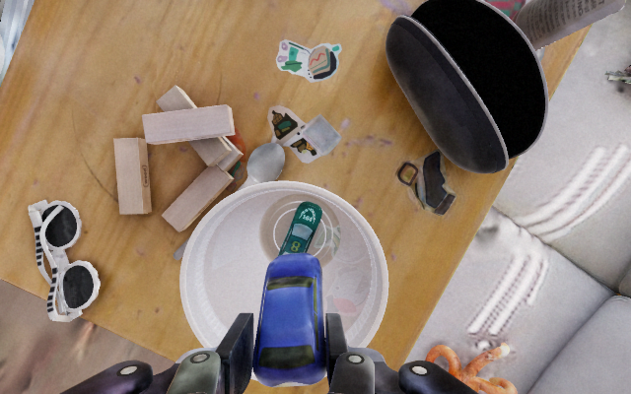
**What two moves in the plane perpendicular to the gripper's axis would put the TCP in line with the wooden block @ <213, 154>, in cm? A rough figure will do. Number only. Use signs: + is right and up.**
(-8, +11)

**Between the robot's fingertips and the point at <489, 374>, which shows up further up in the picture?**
the robot's fingertips

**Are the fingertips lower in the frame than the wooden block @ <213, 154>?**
yes

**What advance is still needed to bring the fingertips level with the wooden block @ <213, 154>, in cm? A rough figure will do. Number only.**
13

